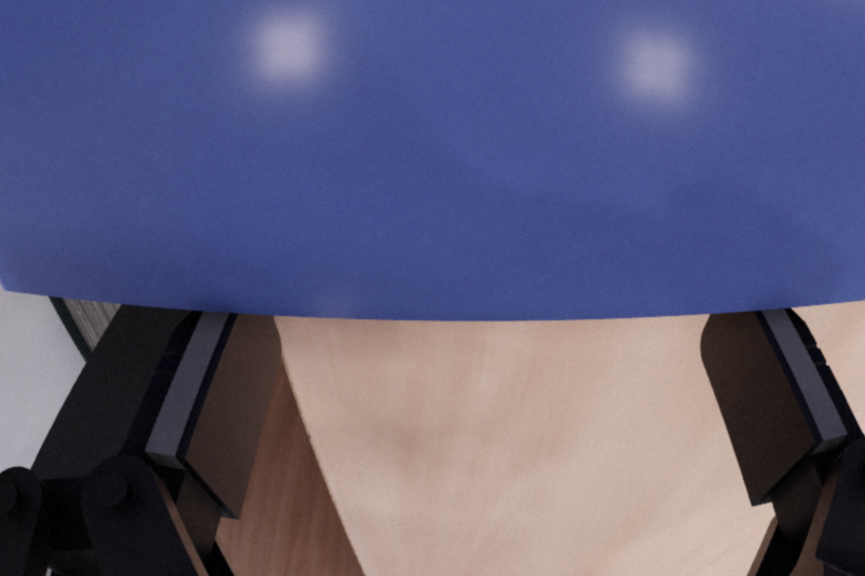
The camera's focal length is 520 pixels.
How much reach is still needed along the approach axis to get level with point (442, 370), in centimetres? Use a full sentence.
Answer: Only counting the approach direction, point (442, 370) is forward of the fingertip plane by 1.9 cm.
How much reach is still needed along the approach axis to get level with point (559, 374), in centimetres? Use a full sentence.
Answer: Only counting the approach direction, point (559, 374) is forward of the fingertip plane by 1.9 cm.
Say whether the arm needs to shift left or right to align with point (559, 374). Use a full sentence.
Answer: Horizontally, point (559, 374) is offset from the gripper to the right.
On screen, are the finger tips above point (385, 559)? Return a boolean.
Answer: True.
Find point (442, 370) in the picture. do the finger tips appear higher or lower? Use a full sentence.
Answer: In the picture, the finger tips appear higher than point (442, 370).
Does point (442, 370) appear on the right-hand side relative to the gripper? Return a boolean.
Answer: false
